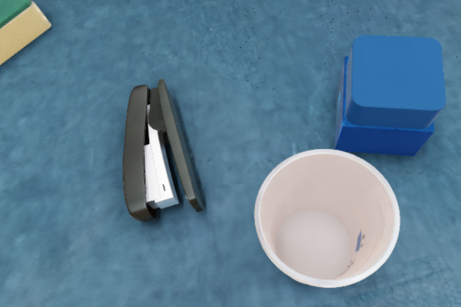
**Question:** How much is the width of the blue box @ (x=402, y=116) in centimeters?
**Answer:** Just about 8.3cm.

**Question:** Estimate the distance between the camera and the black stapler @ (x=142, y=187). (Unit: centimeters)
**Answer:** The camera is 25.0cm from the black stapler @ (x=142, y=187).

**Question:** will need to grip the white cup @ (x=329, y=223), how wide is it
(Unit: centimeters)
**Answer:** Around 7.3cm across.

